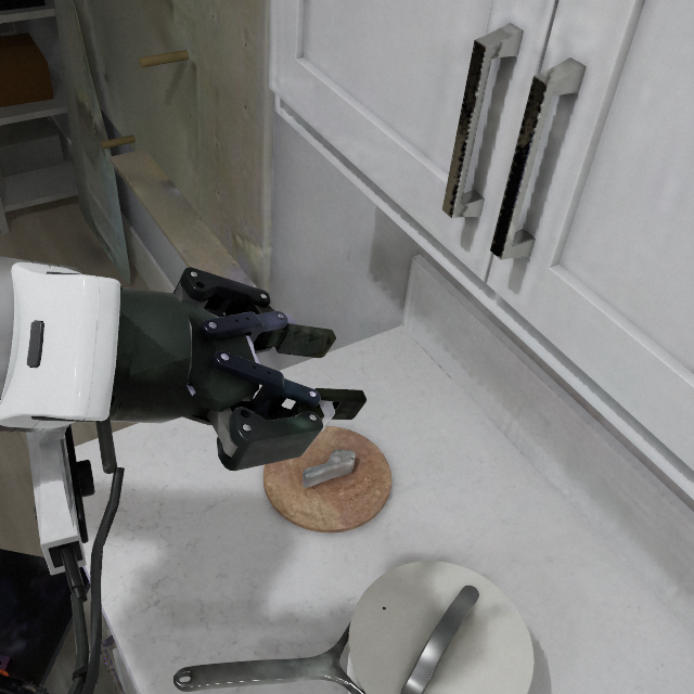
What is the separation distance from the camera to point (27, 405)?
363 mm

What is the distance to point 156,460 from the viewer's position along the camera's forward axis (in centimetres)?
116.5

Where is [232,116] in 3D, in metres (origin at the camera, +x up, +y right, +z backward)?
(0.504, -0.250, -1.755)

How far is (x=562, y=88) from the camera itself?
507 millimetres

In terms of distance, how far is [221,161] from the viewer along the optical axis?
1.89 metres

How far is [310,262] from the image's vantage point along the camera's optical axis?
169.7cm

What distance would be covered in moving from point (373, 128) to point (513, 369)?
1.798ft

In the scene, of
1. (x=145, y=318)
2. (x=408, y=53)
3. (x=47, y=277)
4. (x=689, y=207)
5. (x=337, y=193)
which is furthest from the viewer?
(x=337, y=193)

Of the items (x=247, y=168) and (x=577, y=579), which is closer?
(x=577, y=579)

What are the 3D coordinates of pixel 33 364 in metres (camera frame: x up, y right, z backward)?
(-0.008, -0.141, -0.360)

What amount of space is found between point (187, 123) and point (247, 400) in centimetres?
168.1

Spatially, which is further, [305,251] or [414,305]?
[305,251]

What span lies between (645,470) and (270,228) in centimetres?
105.1

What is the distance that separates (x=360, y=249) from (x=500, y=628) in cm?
79.1

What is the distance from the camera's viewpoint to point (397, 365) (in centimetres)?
134.7

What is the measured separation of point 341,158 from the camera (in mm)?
846

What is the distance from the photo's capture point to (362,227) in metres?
1.46
